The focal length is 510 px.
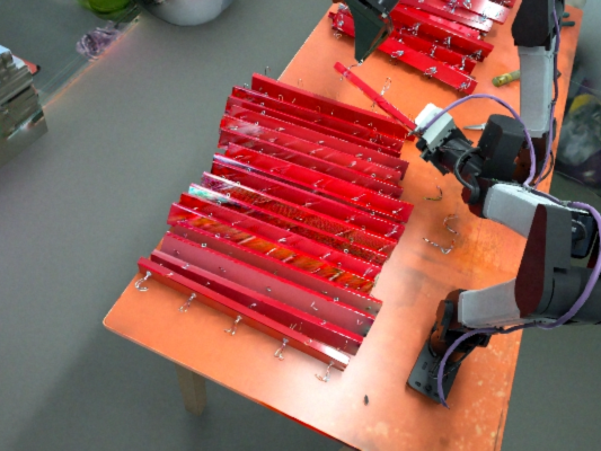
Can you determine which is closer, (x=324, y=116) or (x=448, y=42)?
(x=324, y=116)

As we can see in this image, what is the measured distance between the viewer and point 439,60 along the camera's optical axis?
1318 millimetres

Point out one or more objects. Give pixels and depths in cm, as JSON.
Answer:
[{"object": "red rail", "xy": [281, 139], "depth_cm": 109.2}]

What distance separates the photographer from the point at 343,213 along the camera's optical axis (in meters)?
1.011

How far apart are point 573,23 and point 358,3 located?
3.024ft

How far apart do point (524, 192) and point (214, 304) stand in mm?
532

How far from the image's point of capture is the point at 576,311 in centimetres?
53.5

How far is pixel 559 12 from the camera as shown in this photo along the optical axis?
0.887 m

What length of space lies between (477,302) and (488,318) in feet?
0.136

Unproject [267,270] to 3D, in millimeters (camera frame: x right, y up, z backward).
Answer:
(-60, -82, -931)

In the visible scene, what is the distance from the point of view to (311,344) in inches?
33.78

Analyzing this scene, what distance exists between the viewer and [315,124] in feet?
3.689

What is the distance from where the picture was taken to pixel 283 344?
87.2 cm

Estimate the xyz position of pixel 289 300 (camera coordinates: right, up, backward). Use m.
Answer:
(-0.020, -0.134, -0.909)

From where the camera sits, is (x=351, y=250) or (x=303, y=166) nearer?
(x=351, y=250)

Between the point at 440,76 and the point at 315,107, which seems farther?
the point at 440,76

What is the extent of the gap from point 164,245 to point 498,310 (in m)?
0.577

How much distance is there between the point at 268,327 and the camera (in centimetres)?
86.6
